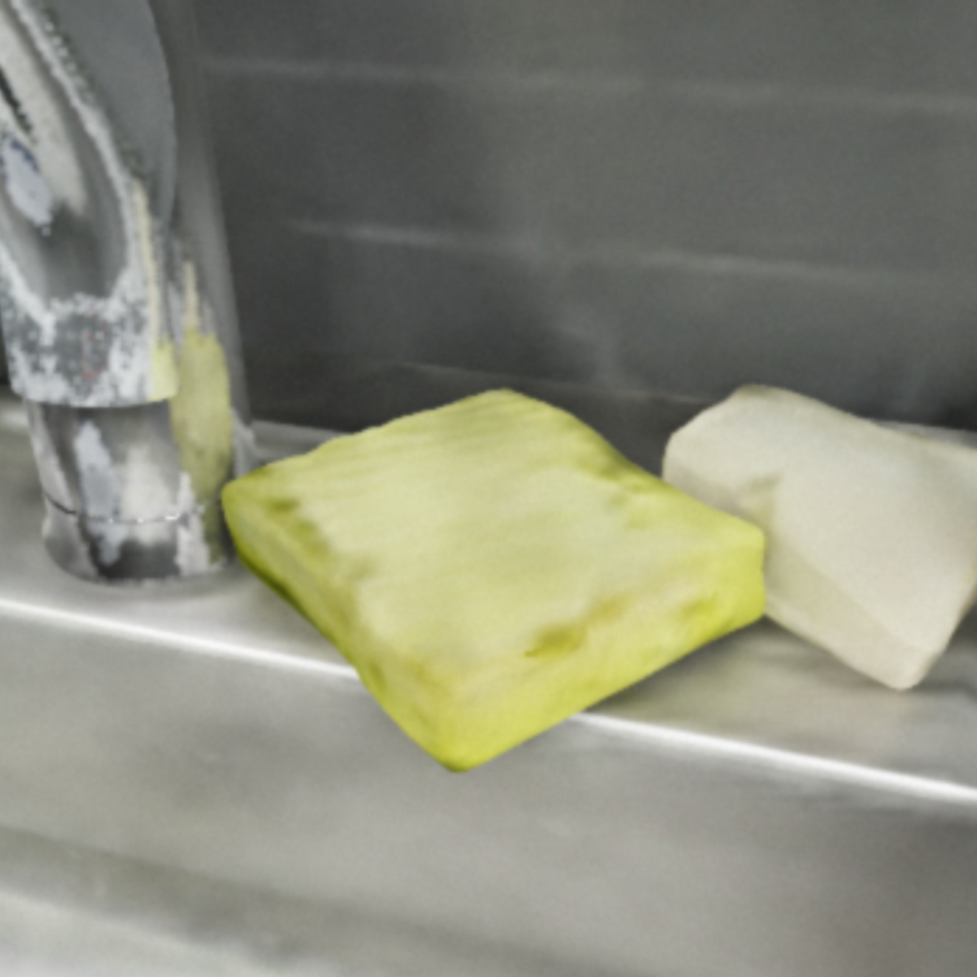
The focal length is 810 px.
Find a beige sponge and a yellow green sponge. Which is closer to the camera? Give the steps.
Beige sponge: pixel (925, 506), depth ≈ 17.9 cm
Yellow green sponge: pixel (456, 596), depth ≈ 15.5 cm
Comparison: 15.5 < 17.9
Answer: yellow green sponge
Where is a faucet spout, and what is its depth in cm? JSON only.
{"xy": [65, 169], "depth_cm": 13.5}
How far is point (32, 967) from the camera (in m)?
0.240
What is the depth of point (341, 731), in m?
0.178
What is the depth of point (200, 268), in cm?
16.3
